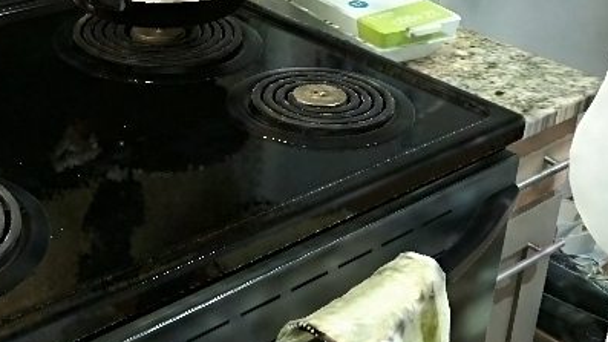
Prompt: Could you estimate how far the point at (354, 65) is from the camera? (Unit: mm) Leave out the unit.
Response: 1205

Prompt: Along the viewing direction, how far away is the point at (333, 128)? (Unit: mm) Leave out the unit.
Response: 1032

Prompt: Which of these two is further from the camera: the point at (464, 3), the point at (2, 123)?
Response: point at (464, 3)

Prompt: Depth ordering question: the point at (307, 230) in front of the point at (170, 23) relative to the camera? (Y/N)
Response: Y

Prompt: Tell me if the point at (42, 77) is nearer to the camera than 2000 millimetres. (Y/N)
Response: Y

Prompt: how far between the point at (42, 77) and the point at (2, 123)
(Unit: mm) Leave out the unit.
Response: 114

